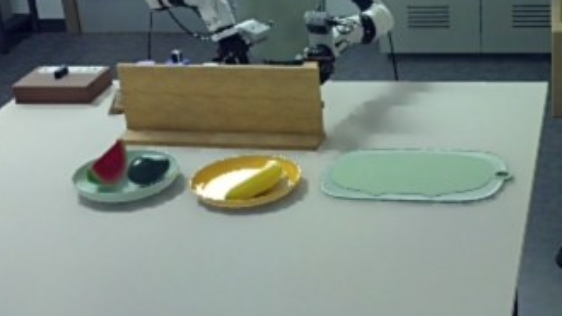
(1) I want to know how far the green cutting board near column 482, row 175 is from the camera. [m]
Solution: 1.93
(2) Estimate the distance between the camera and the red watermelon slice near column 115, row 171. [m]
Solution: 2.05
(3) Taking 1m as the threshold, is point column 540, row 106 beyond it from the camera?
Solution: Yes.
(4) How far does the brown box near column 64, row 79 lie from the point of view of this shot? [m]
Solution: 2.53
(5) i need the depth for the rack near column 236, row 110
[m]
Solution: 2.19
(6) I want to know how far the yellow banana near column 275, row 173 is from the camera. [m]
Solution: 1.96
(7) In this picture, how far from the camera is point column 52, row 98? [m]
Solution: 2.50
